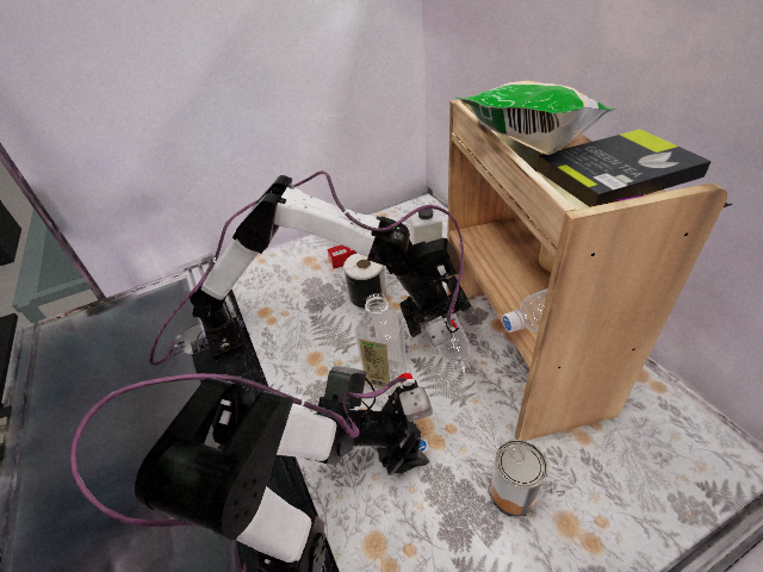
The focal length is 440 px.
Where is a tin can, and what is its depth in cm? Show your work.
Position in the image: (512, 474)
Endpoints: (493, 473), (541, 484)
Size in the image = sqrt((541 - 493)^2 + (484 - 473)^2) = 49 px
True size ≈ 7.0 cm
Distance = focal length * true size / size in the image = 440 * 7.0 / 49 = 62.9 cm
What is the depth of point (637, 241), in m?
0.523
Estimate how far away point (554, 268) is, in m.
0.535
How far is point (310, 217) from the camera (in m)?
0.772
